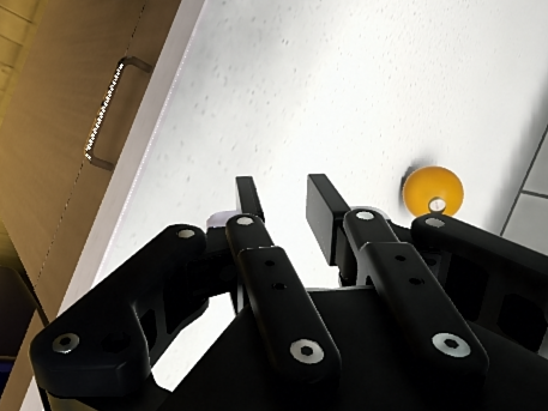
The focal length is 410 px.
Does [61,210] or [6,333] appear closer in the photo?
[61,210]

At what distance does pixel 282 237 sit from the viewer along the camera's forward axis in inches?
15.13

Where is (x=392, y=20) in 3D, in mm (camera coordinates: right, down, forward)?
(108, -173, 403)

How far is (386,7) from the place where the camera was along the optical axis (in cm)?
39.2

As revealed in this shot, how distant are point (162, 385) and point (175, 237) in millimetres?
270

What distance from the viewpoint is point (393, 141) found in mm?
459

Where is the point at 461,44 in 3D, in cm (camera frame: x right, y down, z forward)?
(20.3, -17.9, 49.2)

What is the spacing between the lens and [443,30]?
1.513ft

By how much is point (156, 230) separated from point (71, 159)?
24.1cm

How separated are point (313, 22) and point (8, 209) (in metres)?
0.543

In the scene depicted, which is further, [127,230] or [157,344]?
[127,230]

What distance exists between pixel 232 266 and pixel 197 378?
0.050 metres

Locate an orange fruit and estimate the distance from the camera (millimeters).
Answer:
(425, 181), 460 millimeters

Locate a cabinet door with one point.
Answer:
(82, 25)

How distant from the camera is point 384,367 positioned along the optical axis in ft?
0.268

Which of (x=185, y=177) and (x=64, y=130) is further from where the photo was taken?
(x=64, y=130)

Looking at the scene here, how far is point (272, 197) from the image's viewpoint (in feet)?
1.187

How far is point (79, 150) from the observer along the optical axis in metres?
0.449

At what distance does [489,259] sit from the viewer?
11.5 centimetres
